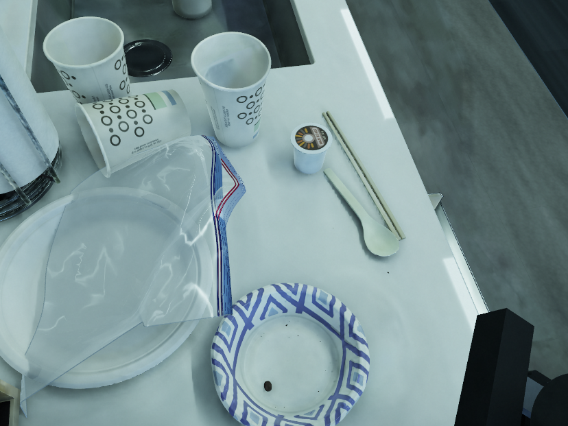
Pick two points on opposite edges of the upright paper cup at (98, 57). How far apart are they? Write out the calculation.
True size ~ 7.7 cm
Edge pixels: (54, 65), (124, 53)
Size in pixels = sqrt((124 - 54)**2 + (65 - 53)**2) = 71 px
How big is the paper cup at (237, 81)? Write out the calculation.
True size ~ 12.9 cm
Edge pixels: (221, 32), (257, 136)
Size in pixels = sqrt((257 - 221)**2 + (136 - 32)**2) = 110 px
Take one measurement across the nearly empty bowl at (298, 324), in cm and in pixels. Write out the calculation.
True size ~ 14.9 cm
Edge pixels: (214, 335), (365, 385)
Size in pixels = sqrt((365 - 214)**2 + (385 - 335)**2) = 159 px
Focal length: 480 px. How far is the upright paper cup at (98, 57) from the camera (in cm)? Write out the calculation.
Distance = focal length * true size / size in pixels = 480 * 7.7 / 71 = 52.1 cm
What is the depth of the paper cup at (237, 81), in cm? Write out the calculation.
Distance = focal length * true size / size in pixels = 480 * 12.9 / 110 = 56.3 cm
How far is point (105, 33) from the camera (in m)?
0.576
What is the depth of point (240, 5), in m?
1.045
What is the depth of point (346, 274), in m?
0.536
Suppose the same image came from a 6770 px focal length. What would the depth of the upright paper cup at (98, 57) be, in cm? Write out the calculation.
Distance = focal length * true size / size in pixels = 6770 * 7.7 / 71 = 734.2 cm
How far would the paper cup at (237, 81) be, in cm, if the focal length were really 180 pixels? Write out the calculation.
Distance = focal length * true size / size in pixels = 180 * 12.9 / 110 = 21.1 cm
